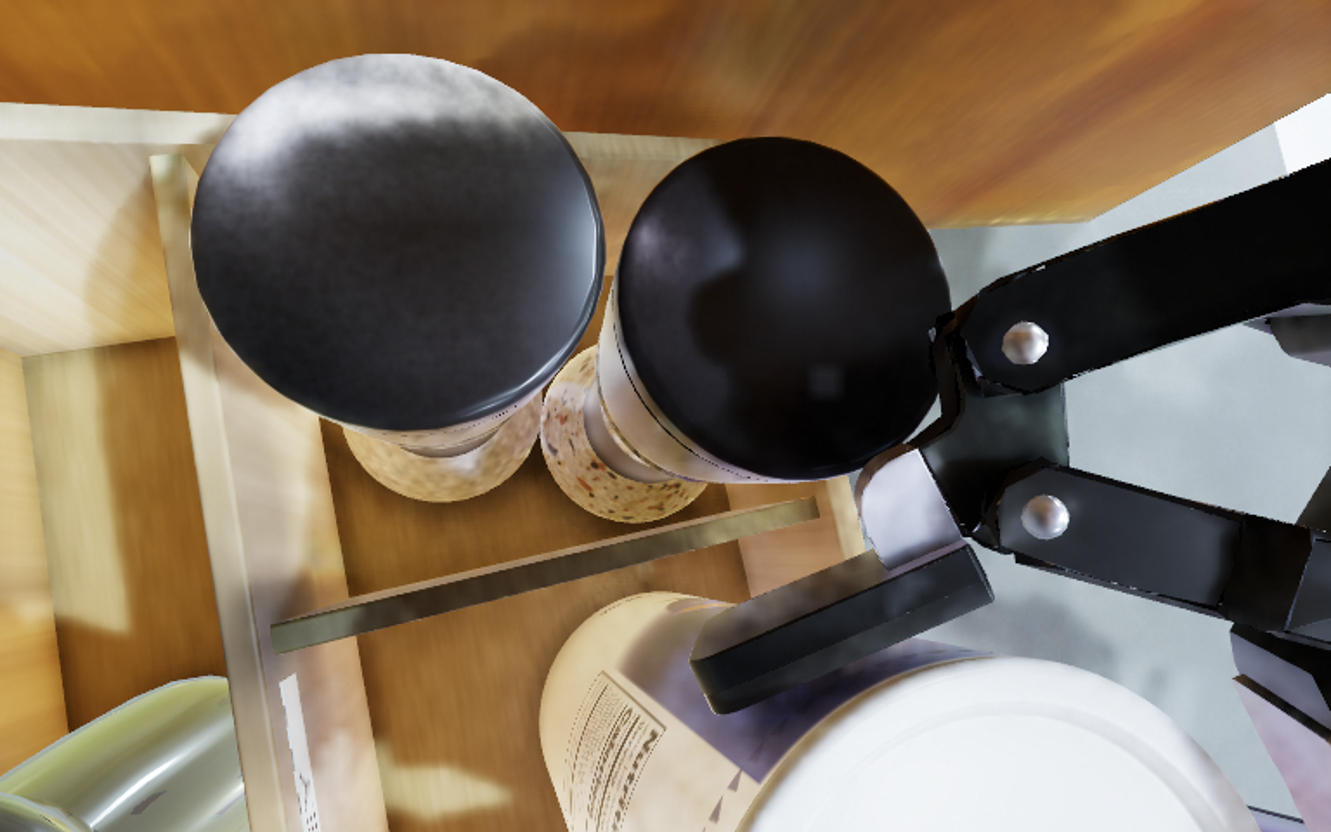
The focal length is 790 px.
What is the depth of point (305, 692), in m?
0.165
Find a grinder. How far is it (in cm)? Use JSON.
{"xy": [442, 302], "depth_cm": 11.5}
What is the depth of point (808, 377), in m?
0.126
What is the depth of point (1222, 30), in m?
0.200
